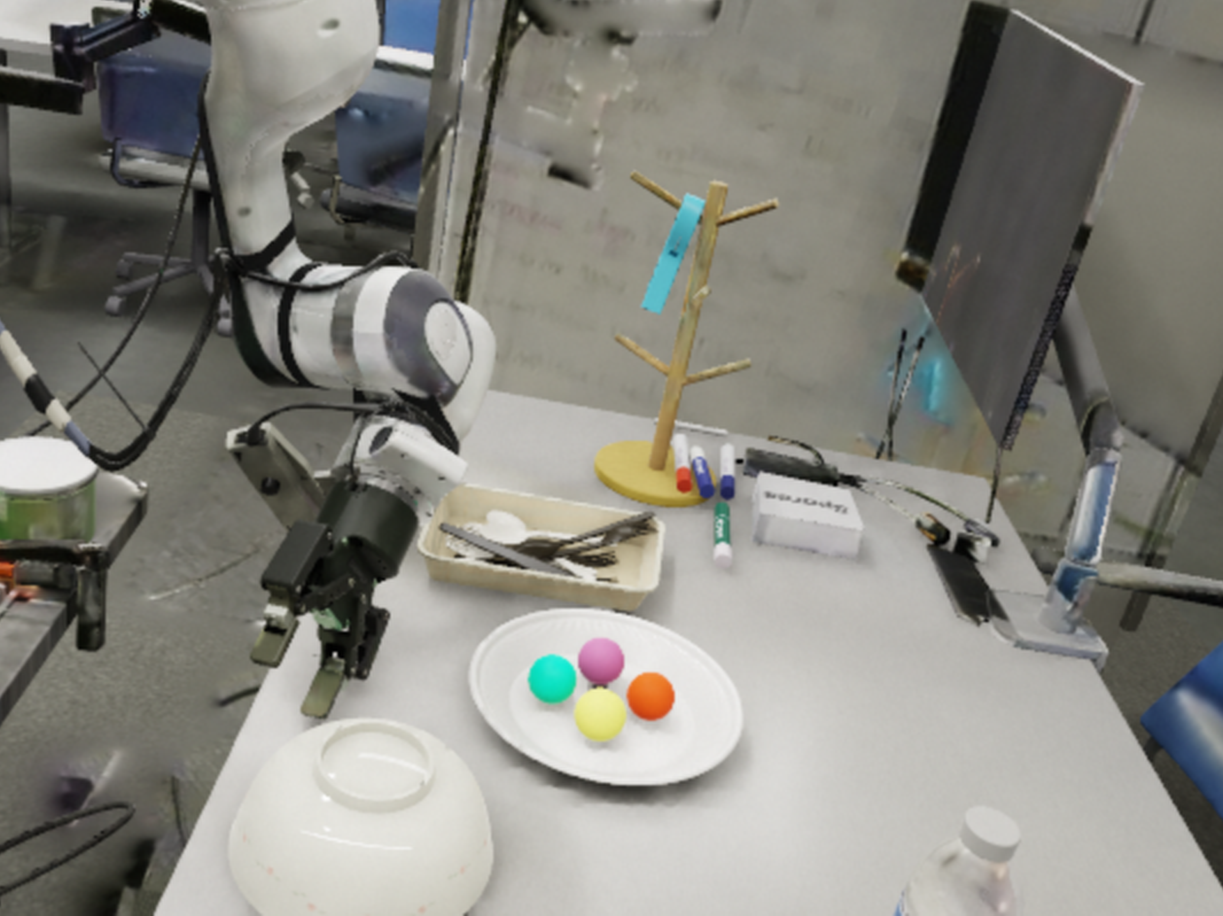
To grasp the small white box at pixel column 806, row 508, the gripper must open about 12 centimetres.
Between the yellow ball at pixel column 604, row 705 and the small white box at pixel column 806, row 508, the greater distance from the camera belongs to the small white box.
The real-world distance between the yellow ball at pixel column 604, row 705 and the wooden mug tree at pixel column 652, row 480 is approximately 46 centimetres.
